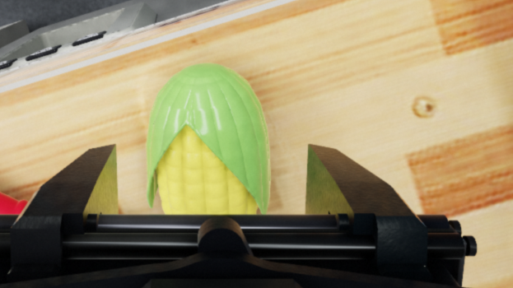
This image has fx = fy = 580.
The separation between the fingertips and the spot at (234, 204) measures 2.8 cm.
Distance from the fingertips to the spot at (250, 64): 6.2 cm.
